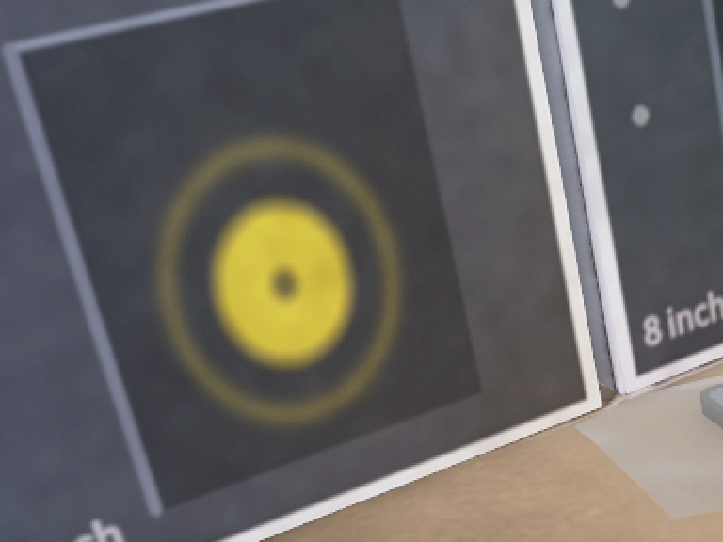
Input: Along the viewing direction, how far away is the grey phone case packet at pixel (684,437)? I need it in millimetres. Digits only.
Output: 328
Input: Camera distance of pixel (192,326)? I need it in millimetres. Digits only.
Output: 322
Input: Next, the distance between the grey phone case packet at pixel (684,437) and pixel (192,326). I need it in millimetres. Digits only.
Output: 212
